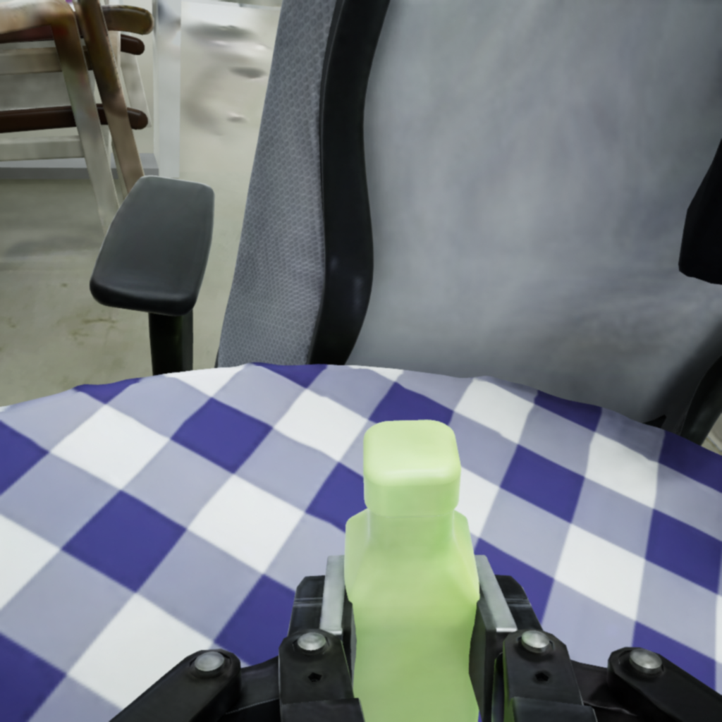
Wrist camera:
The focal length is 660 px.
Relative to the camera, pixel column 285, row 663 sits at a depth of 120 mm.
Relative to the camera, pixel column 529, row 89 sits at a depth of 331 mm.
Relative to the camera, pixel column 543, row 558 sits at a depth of 357 mm.
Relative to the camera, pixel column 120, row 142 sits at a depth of 1344 mm.
